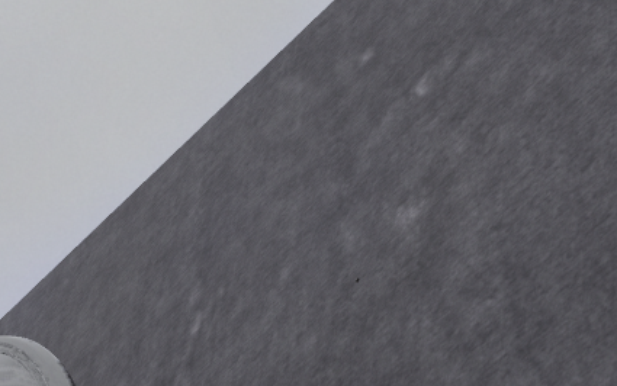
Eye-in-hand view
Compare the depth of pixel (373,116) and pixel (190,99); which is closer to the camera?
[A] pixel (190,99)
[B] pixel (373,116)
[B]
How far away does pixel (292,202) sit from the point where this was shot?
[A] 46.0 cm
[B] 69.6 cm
[B]
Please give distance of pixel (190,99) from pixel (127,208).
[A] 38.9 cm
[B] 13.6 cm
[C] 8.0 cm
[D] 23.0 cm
[C]
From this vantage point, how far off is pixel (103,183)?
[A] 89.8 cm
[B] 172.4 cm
[A]
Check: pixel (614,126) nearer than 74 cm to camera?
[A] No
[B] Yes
[B]
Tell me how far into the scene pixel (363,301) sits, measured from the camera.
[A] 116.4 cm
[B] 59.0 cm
[B]
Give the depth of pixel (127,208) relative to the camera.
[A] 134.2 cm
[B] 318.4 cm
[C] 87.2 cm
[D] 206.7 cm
[C]
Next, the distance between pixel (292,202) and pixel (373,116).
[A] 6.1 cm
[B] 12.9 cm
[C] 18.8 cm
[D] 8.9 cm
[A]
